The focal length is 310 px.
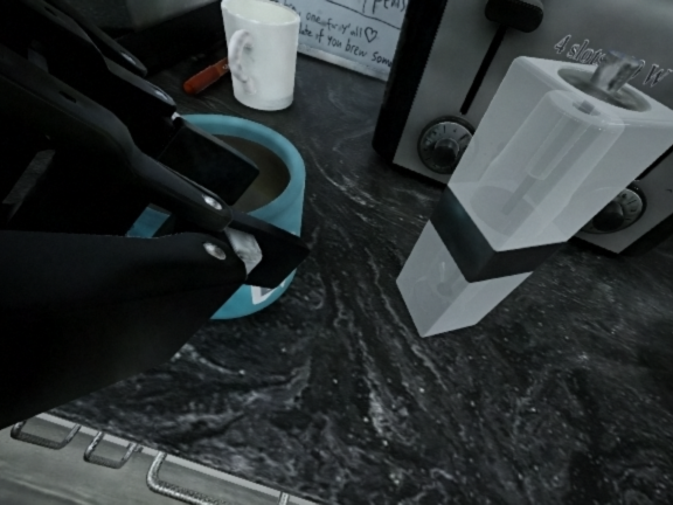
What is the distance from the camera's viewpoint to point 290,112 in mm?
352

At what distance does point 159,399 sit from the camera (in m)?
0.159

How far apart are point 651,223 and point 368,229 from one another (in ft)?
0.762

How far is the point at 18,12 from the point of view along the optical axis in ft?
0.223

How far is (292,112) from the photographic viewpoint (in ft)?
1.156

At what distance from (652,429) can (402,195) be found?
0.240 m

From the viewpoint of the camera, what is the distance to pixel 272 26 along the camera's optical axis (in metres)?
0.283

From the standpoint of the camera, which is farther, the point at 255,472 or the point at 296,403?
the point at 296,403

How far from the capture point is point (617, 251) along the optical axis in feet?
0.861

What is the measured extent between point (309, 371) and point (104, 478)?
3.171 feet

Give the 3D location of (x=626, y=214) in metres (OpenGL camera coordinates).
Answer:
(0.235, 0.031, -0.232)

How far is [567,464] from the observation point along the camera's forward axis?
0.162 metres

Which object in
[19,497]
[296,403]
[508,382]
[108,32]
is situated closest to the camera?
[296,403]

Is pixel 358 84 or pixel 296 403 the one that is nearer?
pixel 296 403

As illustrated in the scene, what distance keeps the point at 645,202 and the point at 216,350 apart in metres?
0.324

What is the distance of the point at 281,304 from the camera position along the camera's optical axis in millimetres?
200

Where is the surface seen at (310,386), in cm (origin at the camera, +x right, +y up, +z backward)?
(-1.3, -7.4, -17.1)
